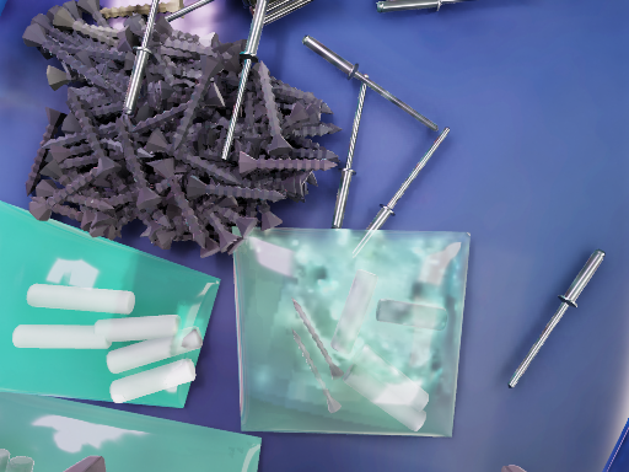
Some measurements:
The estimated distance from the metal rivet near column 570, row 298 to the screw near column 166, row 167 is twelve centimetres.
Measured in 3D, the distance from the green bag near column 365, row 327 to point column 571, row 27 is eleven centimetres.
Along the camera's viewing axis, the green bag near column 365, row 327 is fourteen centimetres out.
